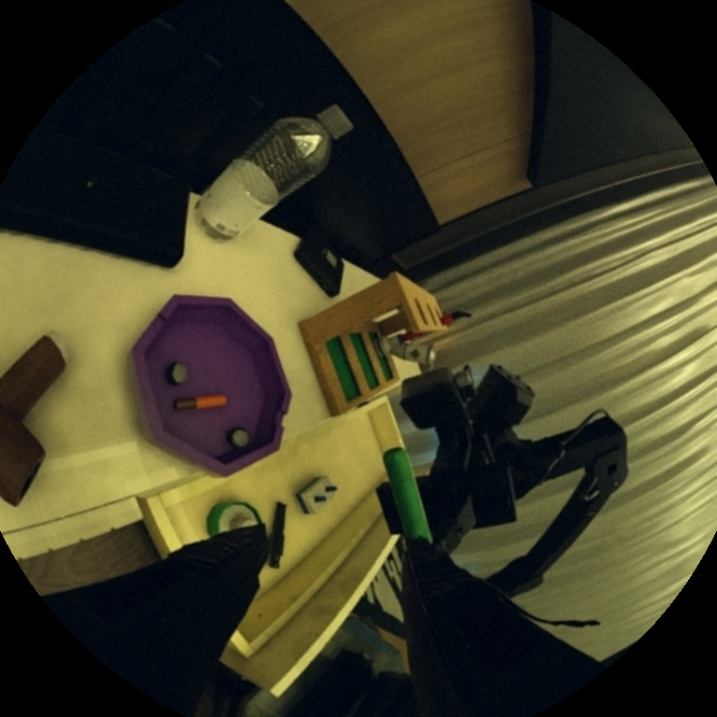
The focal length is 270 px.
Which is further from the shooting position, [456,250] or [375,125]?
[456,250]

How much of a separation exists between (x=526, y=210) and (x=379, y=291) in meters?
0.741

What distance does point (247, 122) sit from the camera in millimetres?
211

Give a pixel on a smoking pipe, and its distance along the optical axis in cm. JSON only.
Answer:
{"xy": [51, 361], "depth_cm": 8.1}

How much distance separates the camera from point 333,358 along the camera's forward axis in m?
0.380

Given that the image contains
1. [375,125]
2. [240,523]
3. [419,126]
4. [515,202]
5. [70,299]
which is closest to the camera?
[70,299]

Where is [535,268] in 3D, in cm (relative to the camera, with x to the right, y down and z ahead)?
(66.5, -33.8, 84.3)

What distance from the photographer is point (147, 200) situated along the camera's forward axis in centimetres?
15.7

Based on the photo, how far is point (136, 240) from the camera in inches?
5.81

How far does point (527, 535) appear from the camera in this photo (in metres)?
0.924

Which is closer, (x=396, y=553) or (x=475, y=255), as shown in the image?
(x=475, y=255)

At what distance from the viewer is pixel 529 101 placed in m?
0.251

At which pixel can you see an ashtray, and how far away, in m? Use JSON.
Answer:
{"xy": [246, 371], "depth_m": 0.239}

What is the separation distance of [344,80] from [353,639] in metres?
0.919

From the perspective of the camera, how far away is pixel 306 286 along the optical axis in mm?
397

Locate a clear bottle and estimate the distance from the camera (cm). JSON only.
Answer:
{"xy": [262, 181], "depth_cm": 20.1}

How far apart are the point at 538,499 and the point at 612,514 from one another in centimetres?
43.3

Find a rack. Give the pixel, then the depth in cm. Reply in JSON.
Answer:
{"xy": [352, 337], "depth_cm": 45.4}

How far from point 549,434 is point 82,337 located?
1351 mm

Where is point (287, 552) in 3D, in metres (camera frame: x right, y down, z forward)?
(-0.102, 0.278, 0.315)

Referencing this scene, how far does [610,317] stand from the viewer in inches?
30.94
